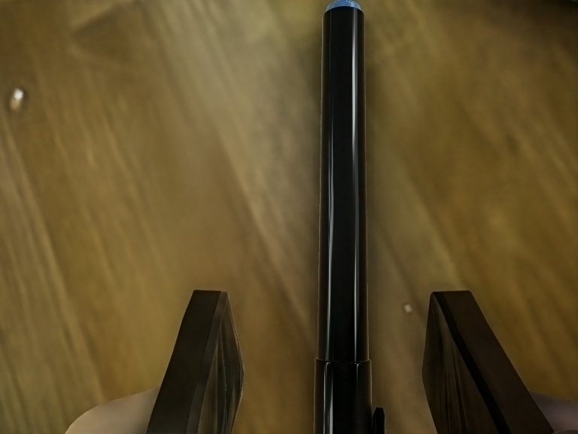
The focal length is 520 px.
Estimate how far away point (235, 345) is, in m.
0.09
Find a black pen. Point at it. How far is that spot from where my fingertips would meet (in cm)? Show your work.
Where the fingertips would meet: pixel (335, 336), depth ≈ 10.3 cm
Black pen: pixel (341, 71), depth ≈ 12.2 cm
Forward = object depth − fingertip depth = 12.2 − 10.3 = 1.9 cm
Right of the fingertips ≈ 0.3 cm
Down from the fingertips ≈ -5.8 cm
Straight-line distance = √(forward² + right² + down²) = √(1.9² + 0.3² + (-5.8)²) = 6.1 cm
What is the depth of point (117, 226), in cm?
13.7
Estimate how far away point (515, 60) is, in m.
0.13
